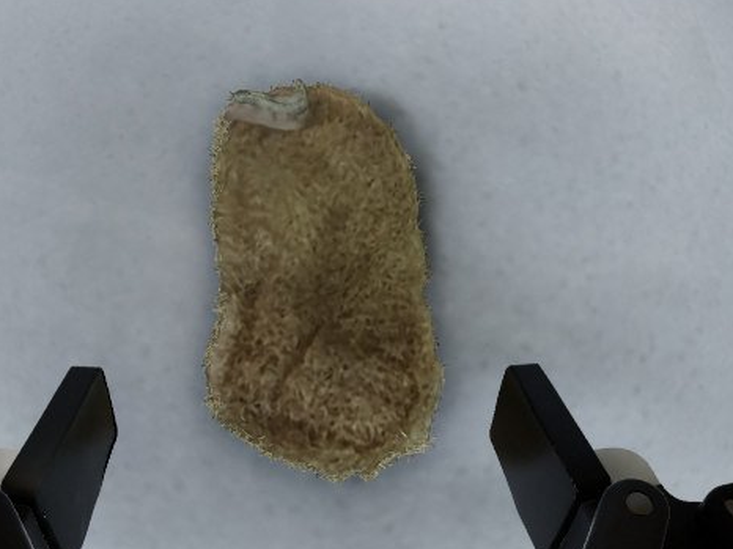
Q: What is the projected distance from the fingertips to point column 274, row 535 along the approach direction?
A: 15 mm
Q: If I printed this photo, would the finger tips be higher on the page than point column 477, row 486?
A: yes
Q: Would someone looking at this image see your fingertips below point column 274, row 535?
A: no
